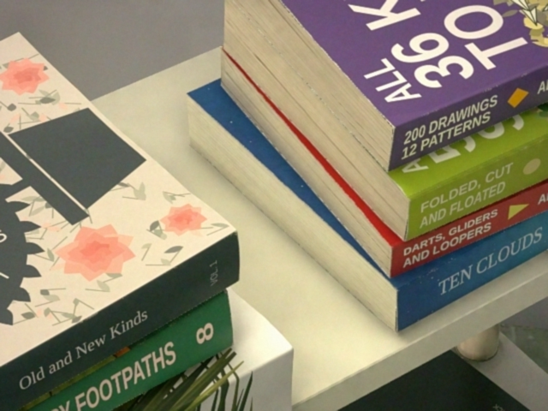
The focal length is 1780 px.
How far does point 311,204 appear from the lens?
27.37 inches

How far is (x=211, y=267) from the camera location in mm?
590

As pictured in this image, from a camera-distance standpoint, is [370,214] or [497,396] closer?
[370,214]

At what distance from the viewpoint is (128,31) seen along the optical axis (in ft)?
3.624

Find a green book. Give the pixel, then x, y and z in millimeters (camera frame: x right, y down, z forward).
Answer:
(494, 162), at (81, -16, 652)

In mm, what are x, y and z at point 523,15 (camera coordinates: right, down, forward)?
(95, -72, 673)

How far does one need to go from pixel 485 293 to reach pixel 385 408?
0.990 feet

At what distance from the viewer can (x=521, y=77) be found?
0.651m

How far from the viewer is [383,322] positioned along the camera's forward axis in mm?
682

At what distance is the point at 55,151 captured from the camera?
0.620 meters

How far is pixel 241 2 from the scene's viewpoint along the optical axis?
27.50 inches

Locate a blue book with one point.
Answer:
(230, 150)

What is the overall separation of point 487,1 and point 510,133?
0.176 feet

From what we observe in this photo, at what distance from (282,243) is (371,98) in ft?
0.333

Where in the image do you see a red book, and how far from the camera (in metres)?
(339,198), 0.680 metres

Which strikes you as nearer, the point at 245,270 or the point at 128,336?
the point at 128,336

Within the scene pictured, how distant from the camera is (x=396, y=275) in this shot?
666 millimetres

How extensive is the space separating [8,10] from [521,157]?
54.2 cm

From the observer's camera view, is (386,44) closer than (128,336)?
No

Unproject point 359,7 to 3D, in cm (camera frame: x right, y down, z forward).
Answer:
(3.2, -7.5, 67.0)
